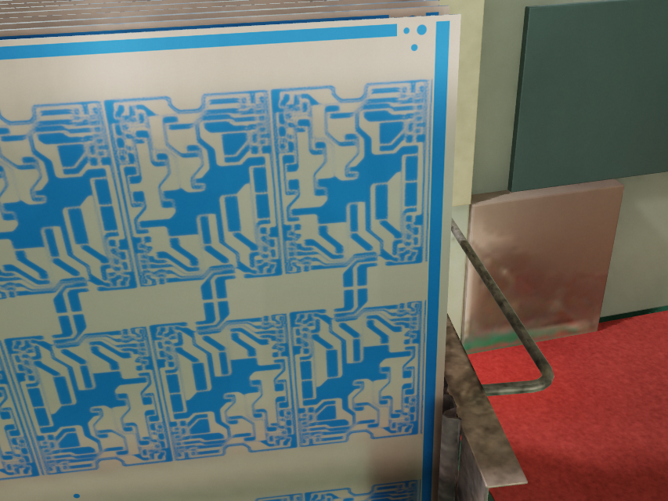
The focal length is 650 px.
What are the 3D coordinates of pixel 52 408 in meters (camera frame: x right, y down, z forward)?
(-0.111, 0.062, 0.255)

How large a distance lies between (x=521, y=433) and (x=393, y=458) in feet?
4.895

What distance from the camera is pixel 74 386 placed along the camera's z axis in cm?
25.2

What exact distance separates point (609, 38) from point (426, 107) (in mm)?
1639

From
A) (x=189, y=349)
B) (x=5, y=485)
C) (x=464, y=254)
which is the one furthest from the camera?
(x=464, y=254)

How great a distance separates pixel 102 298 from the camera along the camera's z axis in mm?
236

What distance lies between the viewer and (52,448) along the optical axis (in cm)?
26.4

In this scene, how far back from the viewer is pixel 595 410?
1.721 meters

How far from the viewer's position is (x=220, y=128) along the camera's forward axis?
21.3cm

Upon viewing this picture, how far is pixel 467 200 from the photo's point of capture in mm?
1712

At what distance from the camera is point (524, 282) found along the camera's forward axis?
1.875 metres

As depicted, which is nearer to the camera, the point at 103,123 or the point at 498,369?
the point at 103,123

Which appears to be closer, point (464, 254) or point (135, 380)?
point (135, 380)

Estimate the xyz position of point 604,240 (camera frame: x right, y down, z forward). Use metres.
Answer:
(0.778, -0.028, 1.871)

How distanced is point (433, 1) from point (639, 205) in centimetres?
191.3

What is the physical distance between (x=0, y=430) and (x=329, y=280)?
0.144m

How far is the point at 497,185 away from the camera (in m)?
1.787

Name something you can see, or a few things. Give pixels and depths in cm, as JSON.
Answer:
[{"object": "rusty metal rack", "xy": [480, 459], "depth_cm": 24.7}]
